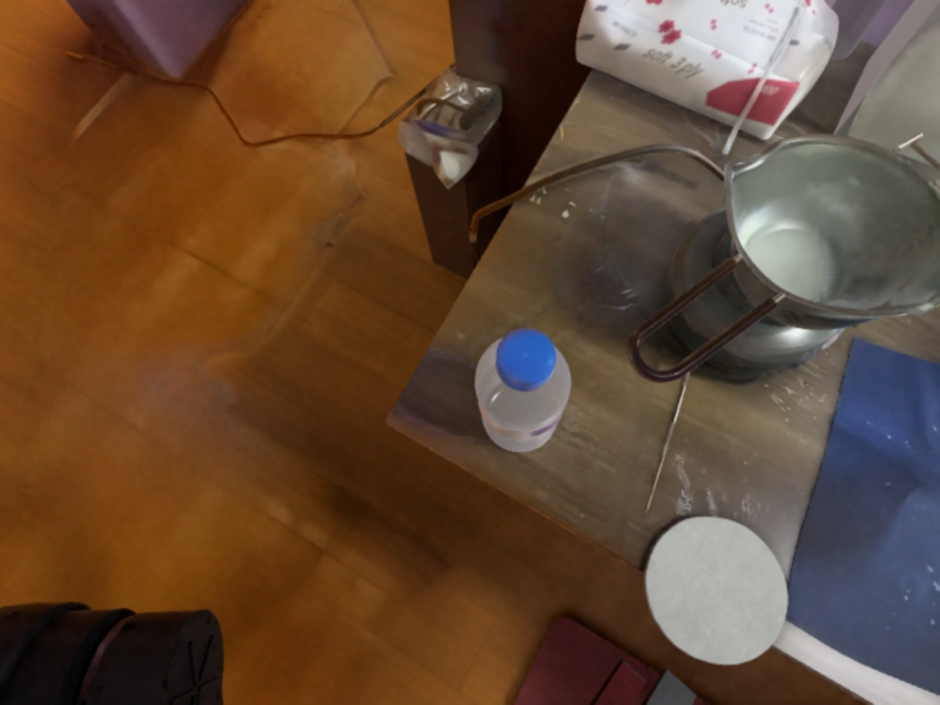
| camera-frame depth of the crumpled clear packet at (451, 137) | 32.6 inches. |
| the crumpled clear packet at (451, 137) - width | 6.6 inches. |
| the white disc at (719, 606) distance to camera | 16.1 inches. |
